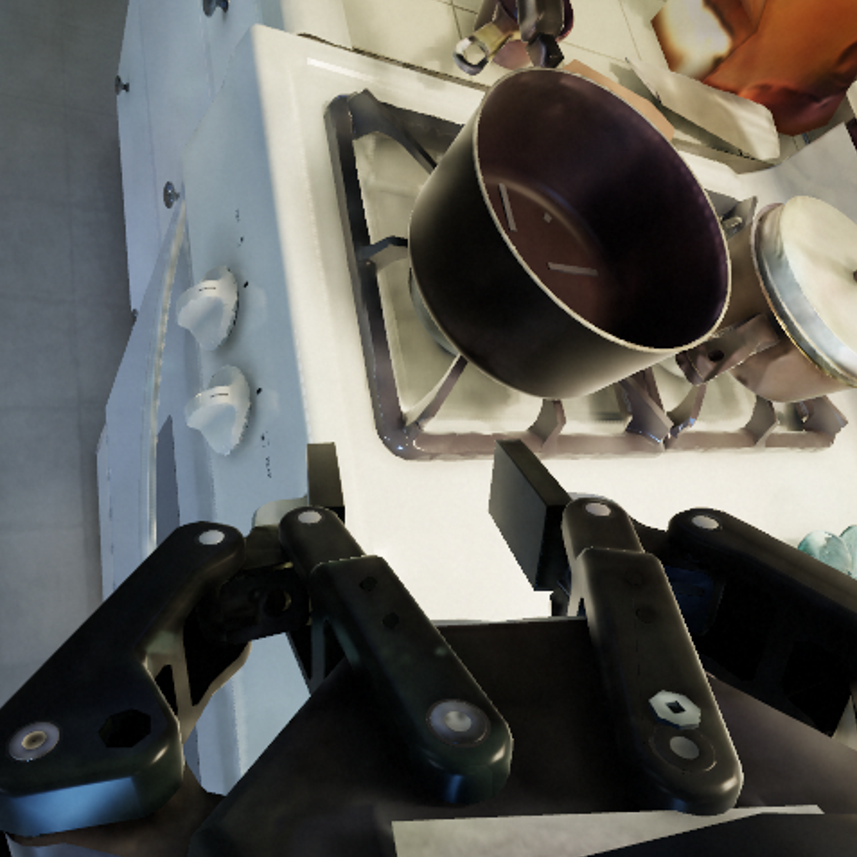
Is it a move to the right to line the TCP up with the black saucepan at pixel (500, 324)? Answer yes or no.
Yes

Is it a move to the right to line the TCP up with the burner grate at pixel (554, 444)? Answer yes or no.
Yes

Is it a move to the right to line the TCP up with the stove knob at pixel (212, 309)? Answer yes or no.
No

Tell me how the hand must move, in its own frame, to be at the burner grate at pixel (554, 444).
Right by 0.135 m, then down by 0.092 m, then forward by 0.227 m

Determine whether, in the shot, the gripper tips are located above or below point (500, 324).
Below

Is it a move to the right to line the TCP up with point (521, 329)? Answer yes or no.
Yes

